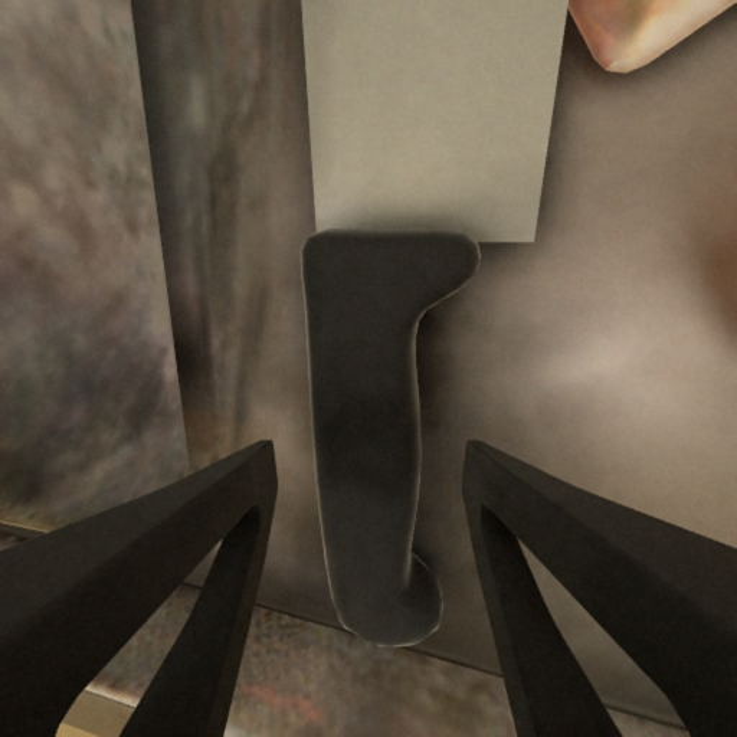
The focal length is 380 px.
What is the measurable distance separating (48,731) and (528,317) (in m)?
0.10

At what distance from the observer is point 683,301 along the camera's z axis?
85mm

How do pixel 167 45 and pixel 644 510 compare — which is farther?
pixel 644 510

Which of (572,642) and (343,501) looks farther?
(572,642)

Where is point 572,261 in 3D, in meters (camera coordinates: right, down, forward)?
(0.046, -0.024, 0.087)

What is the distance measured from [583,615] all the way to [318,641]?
0.10 m

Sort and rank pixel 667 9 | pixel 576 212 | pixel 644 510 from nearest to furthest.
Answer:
pixel 667 9, pixel 576 212, pixel 644 510

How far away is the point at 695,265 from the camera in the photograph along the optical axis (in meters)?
0.08

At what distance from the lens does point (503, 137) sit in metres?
0.07

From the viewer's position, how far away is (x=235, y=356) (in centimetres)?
11.6

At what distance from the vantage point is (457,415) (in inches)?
4.26

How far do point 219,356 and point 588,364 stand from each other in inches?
4.07

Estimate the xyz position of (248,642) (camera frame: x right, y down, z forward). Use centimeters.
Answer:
(-4.8, 10.9, 15.2)

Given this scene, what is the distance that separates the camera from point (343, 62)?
70 mm

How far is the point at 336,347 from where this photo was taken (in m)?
0.08

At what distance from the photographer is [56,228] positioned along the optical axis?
0.224 feet

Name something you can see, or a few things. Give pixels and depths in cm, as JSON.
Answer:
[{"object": "black handled knife", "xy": [413, 223], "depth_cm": 7.9}]

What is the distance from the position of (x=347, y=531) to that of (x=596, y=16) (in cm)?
12.0
